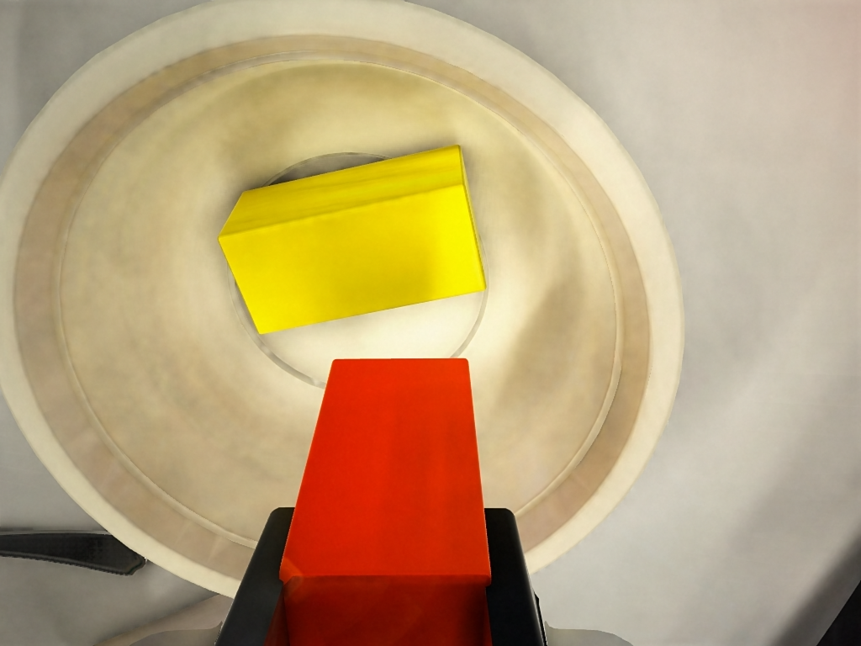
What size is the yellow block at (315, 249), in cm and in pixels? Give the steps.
Physical span ≈ 6.1 cm
Opposite edges: (229, 267), (475, 216)
Apparent span = √((475 − 229)² + (267 − 216)²) = 251 px
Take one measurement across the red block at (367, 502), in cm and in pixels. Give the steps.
Physical span ≈ 2.8 cm
Opposite edges: (297, 502), (483, 502)
Apparent span = 483 − 297 = 186 px
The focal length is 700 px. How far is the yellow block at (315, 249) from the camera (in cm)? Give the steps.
Depth = focal length × physical span / apparent span = 700 × 6.1 / 251 = 17.0 cm
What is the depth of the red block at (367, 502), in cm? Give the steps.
Depth = focal length × physical span / apparent span = 700 × 2.8 / 186 = 10.5 cm
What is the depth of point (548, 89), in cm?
12.8
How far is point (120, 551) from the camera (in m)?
0.257
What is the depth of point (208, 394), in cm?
21.1
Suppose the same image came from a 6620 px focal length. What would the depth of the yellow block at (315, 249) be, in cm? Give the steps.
Depth = focal length × physical span / apparent span = 6620 × 6.1 / 251 = 160.9 cm
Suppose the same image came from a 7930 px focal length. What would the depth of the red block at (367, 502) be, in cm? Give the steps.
Depth = focal length × physical span / apparent span = 7930 × 2.8 / 186 = 119.4 cm
